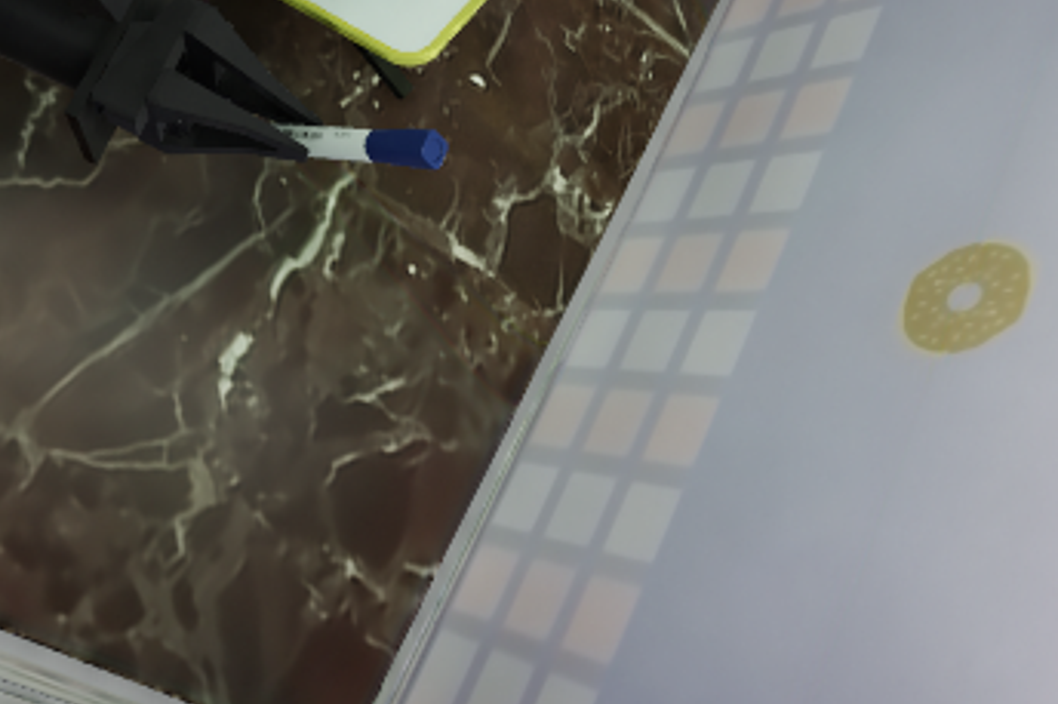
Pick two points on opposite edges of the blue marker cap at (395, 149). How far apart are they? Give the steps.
Physical size ≈ 4.2 cm
Opposite edges: (365, 149), (449, 149)
Size in the image = 449 - 365 = 84 px
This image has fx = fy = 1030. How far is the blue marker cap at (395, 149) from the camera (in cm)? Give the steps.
Depth = focal length × physical size / size in the image = 1030 × 4.2 / 84 = 51.5 cm
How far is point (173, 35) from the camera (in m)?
0.494
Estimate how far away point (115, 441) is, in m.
0.673
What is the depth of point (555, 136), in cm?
89.6
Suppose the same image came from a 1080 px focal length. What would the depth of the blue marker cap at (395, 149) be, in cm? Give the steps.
Depth = focal length × physical size / size in the image = 1080 × 4.2 / 84 = 54.0 cm
